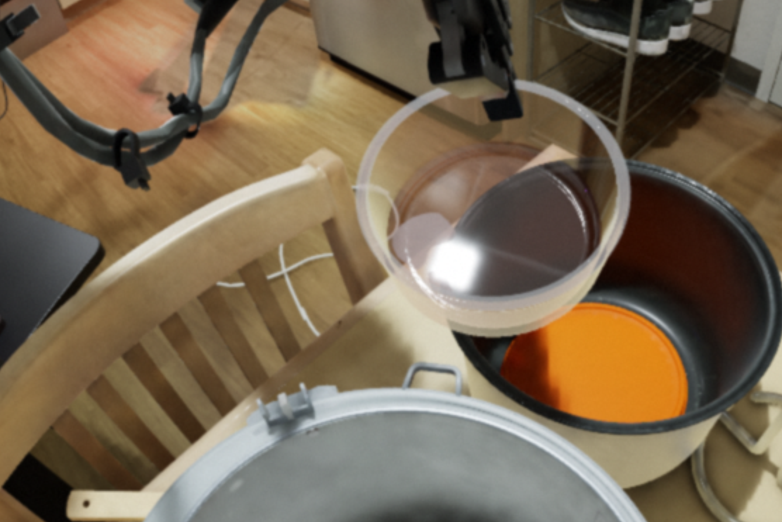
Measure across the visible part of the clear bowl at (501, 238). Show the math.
Physical span ≈ 15.3 cm
Edge pixels: (422, 313), (554, 90)
Span in pixels = √((554 − 422)² + (313 − 90)²) = 259 px
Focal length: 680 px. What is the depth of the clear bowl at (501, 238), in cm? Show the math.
Depth = focal length × physical span / span in pixels = 680 × 15.3 / 259 = 40.2 cm
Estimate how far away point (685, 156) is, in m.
1.92
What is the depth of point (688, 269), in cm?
55.9
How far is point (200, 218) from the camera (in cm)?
55.0
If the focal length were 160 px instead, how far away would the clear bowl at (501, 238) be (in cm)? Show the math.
Depth = focal length × physical span / span in pixels = 160 × 15.3 / 259 = 9.5 cm
